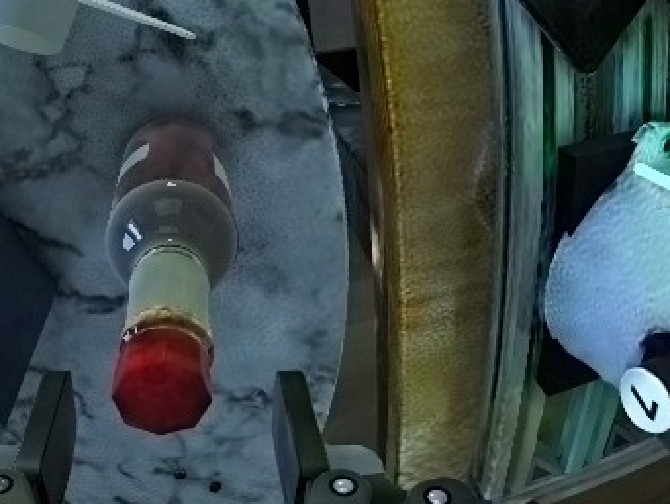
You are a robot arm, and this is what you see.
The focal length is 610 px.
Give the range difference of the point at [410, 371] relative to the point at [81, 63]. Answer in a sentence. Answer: The point at [410, 371] is farther by 17.3 cm.
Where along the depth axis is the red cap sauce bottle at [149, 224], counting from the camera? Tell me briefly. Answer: Roughly 19.9 cm.
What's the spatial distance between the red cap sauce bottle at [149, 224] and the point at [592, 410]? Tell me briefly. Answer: Roughly 39.6 cm.
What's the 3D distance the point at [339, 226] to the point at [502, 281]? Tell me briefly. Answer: Roughly 13.0 cm in a straight line.
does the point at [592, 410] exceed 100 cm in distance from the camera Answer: no
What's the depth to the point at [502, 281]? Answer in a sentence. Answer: It's about 39.8 cm away.
